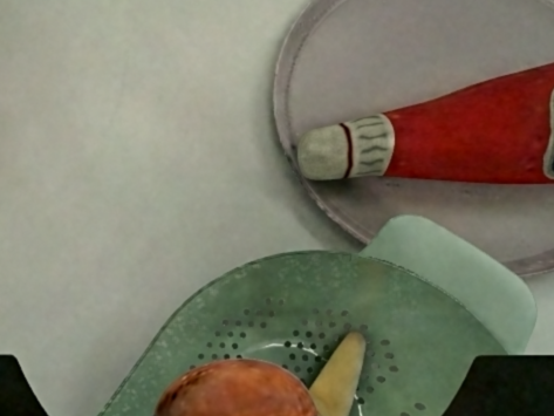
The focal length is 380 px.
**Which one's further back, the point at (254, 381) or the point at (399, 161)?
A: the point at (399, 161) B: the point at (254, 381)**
A: the point at (399, 161)

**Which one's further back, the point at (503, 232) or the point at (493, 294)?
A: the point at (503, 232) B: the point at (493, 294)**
A: the point at (503, 232)

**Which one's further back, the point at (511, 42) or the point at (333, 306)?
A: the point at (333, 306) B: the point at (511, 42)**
B: the point at (511, 42)

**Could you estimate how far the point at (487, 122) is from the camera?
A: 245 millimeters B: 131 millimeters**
A: 245 millimeters

